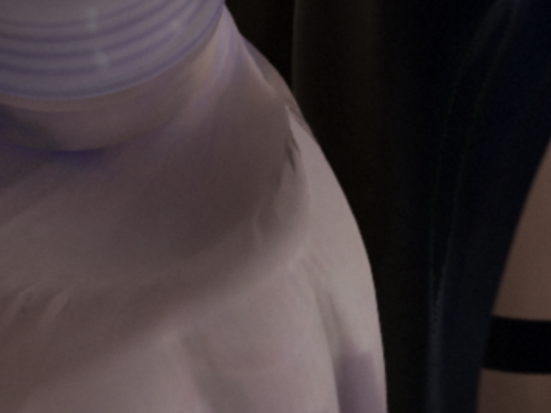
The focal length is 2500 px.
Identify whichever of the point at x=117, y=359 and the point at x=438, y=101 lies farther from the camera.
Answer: point at x=438, y=101
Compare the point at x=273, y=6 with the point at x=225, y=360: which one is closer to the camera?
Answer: point at x=225, y=360
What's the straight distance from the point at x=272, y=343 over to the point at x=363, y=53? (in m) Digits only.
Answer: 0.131
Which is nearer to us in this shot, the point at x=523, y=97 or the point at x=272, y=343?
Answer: point at x=272, y=343
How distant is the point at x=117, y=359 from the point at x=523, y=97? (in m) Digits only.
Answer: 0.123
